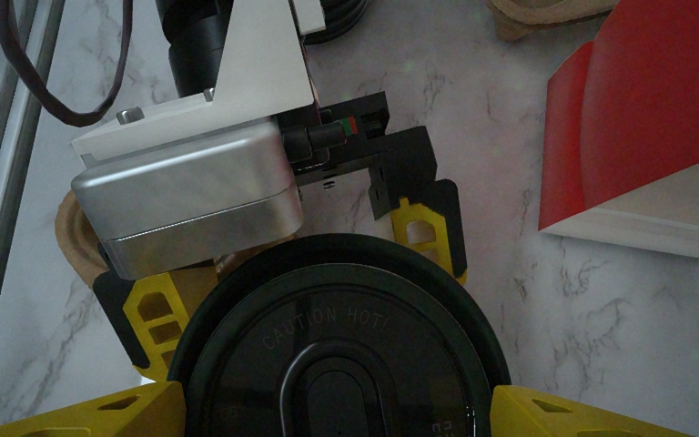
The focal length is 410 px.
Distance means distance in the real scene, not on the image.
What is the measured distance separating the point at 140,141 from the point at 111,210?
0.016 meters

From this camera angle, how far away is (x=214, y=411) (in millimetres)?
92

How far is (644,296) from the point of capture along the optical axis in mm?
247

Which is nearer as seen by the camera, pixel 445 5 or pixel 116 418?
pixel 116 418

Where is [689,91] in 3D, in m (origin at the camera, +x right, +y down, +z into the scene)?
(0.119, -0.044, 0.143)

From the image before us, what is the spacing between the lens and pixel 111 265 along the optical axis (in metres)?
0.142

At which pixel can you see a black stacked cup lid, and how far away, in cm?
[308,42], 28.1 cm

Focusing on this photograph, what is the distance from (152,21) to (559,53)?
0.284 meters

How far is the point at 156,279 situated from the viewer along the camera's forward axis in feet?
0.469

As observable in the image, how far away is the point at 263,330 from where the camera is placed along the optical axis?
9.6 centimetres

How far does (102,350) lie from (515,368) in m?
0.240

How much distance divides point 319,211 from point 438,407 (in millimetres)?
176

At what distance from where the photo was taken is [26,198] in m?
0.259

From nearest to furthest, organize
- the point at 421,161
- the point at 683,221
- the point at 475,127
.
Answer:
1. the point at 421,161
2. the point at 683,221
3. the point at 475,127

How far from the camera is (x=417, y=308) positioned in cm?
9.7

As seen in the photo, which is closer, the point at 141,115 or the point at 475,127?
the point at 141,115

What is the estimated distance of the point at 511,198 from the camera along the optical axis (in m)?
0.260

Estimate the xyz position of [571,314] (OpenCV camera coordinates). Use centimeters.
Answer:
(13.2, 5.7, 24.4)
